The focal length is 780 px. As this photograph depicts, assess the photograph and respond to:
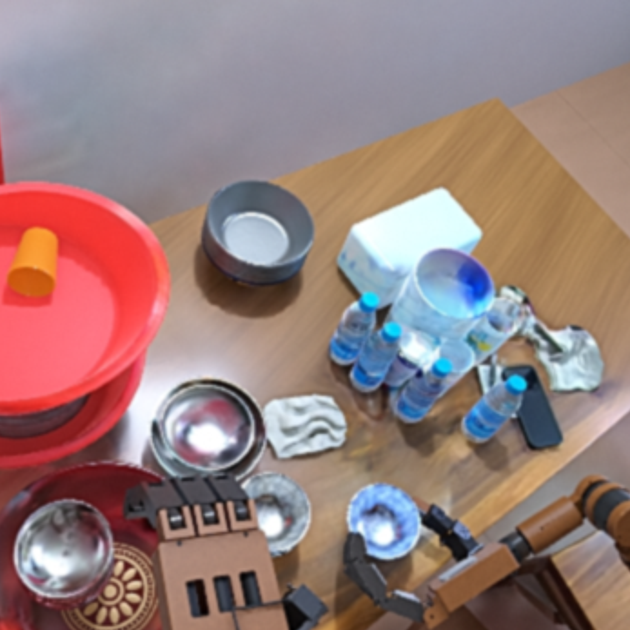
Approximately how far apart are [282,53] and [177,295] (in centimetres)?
86.5

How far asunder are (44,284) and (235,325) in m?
0.35

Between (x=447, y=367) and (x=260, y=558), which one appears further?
(x=447, y=367)

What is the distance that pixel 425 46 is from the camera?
2384 millimetres

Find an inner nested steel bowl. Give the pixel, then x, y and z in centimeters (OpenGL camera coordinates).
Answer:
(187, 425), at (-20.7, -18.1, -127.9)

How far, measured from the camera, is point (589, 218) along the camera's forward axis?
1818mm

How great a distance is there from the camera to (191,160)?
2137mm

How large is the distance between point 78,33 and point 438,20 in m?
1.16

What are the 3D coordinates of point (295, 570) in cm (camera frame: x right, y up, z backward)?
(-3.1, -39.9, -121.6)

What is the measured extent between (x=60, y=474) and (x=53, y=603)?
6.53 inches

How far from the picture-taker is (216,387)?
1271 mm

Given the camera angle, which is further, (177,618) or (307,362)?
(307,362)

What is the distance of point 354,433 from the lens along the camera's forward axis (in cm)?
136.9

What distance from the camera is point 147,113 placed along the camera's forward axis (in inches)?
73.83

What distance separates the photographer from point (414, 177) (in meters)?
1.74

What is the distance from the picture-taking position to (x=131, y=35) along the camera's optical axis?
5.403ft

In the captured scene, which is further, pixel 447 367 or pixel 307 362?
pixel 307 362

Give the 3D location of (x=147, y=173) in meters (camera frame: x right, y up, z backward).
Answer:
(-0.437, 0.372, -2.066)
